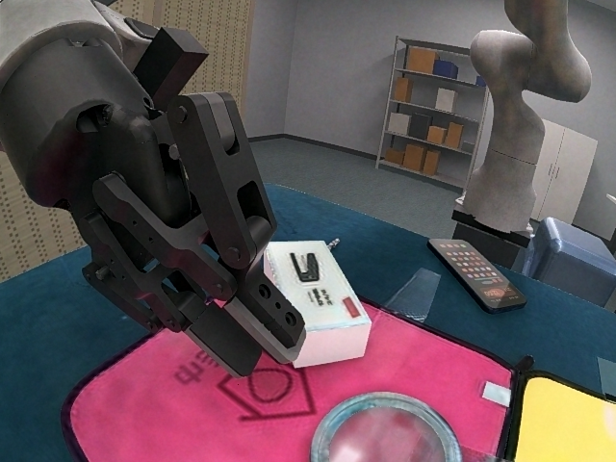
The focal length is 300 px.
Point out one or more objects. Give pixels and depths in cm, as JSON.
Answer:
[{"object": "black rectangular slab", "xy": [492, 295], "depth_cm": 32.4}]

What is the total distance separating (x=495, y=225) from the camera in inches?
19.92

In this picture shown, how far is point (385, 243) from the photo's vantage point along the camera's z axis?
0.439 metres

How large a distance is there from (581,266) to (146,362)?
0.729 meters

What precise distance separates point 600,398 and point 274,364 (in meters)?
0.338

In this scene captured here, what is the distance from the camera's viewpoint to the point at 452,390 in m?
0.209

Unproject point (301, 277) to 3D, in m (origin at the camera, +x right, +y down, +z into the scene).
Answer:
(-0.005, 0.040, 0.258)

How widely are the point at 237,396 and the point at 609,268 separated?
0.708 metres

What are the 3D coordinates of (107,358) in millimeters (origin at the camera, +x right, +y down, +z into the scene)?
(-167, 106, 199)

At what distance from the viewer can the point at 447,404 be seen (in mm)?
196

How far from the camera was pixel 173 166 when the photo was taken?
0.361 ft

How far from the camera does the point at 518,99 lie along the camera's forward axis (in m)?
0.422

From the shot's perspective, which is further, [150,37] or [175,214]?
[150,37]

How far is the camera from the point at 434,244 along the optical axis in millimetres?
429

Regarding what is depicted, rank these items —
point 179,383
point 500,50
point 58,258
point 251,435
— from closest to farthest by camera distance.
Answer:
point 251,435 < point 179,383 < point 58,258 < point 500,50

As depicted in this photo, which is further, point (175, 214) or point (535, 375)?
point (535, 375)

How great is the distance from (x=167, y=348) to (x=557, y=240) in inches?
27.00

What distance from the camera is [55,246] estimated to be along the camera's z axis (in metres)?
0.650
